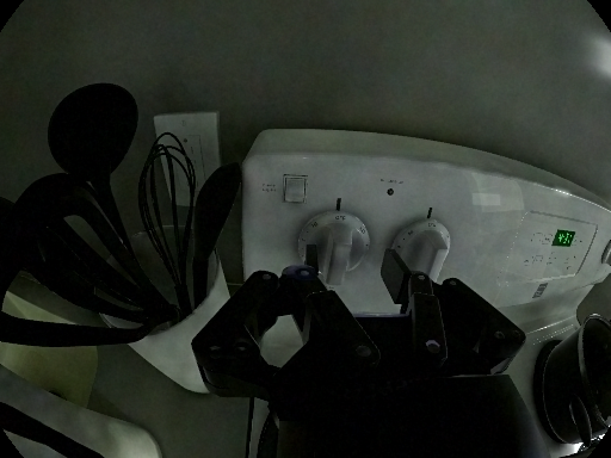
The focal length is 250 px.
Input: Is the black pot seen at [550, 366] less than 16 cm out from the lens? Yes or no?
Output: No
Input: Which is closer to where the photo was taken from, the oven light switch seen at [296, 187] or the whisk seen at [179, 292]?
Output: The oven light switch
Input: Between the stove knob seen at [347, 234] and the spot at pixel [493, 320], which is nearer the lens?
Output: The spot at pixel [493, 320]
